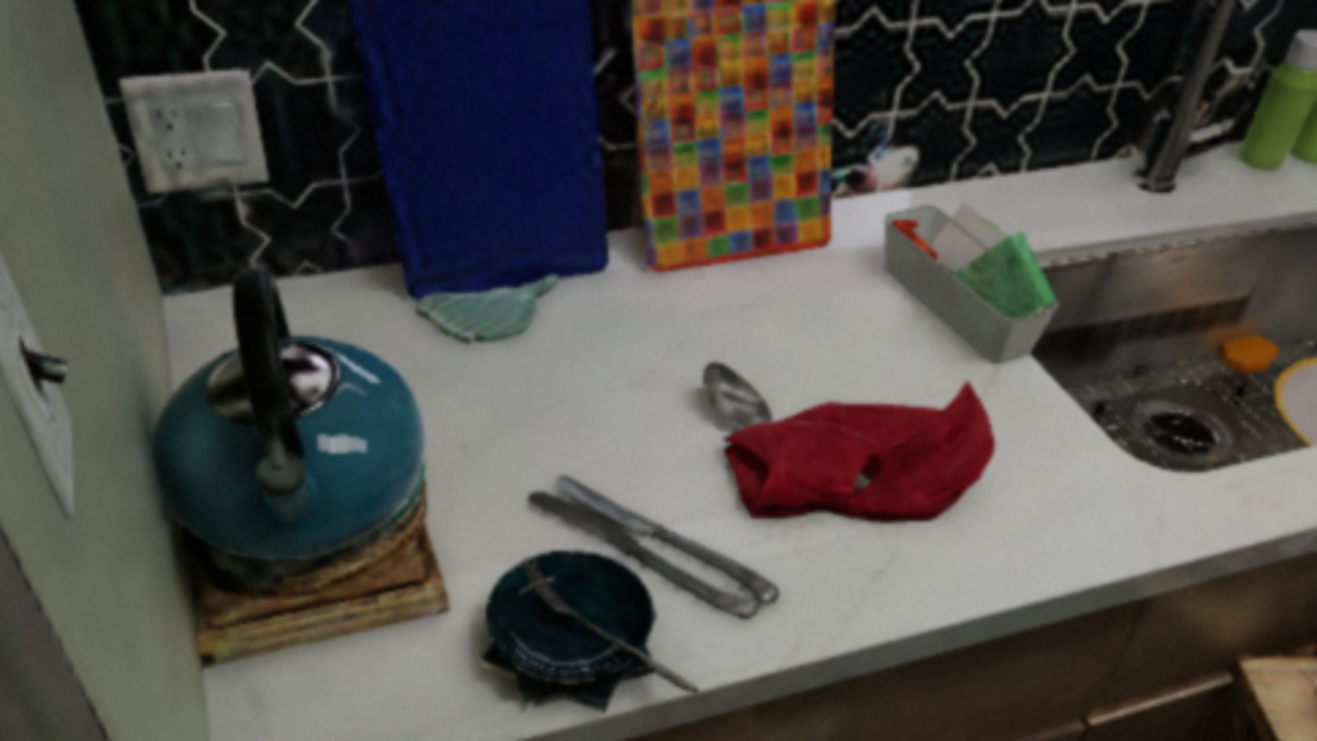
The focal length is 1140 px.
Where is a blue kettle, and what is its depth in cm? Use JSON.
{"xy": [229, 500], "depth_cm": 81.6}
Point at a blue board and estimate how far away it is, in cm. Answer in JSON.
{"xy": [514, 142], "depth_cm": 117.9}
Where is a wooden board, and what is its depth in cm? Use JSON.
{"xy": [376, 606], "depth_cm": 89.6}
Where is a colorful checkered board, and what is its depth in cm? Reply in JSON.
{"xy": [769, 104], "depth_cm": 124.9}
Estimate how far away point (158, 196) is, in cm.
113.2
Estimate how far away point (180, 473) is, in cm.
82.8
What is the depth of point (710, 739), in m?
0.950
